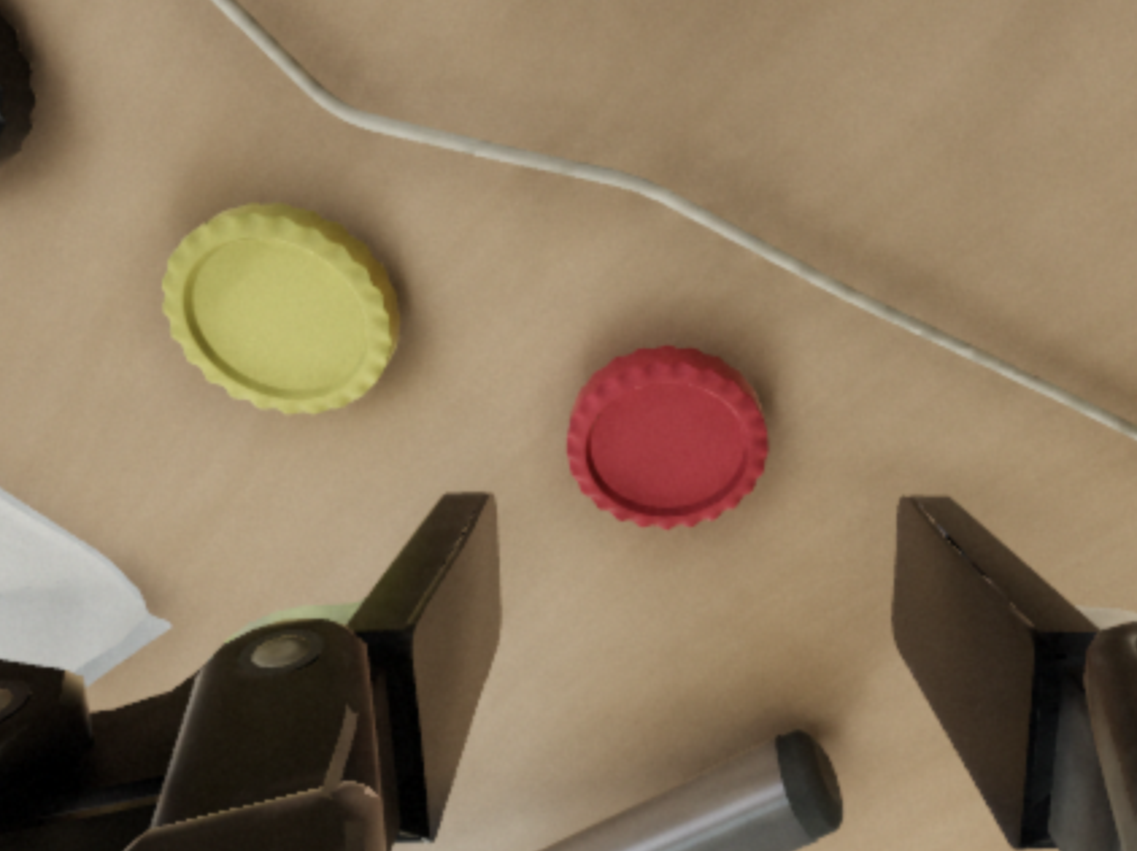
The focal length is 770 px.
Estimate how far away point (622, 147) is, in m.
0.106
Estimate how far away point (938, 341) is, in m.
0.115
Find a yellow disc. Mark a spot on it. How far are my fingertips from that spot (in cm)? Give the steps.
Where the fingertips would meet: pixel (694, 547), depth ≈ 10.8 cm
Yellow disc: pixel (317, 339), depth ≈ 11.3 cm
Ahead = object depth − fingertip depth = 11.3 − 10.8 = 0.5 cm
Right of the fingertips ≈ -5.5 cm
Down from the fingertips ≈ -2.9 cm
Total distance = √(ahead² + right² + down²) = √(0.5² + (-5.5)² + (-2.9)²) = 6.2 cm
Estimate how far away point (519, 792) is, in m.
0.176
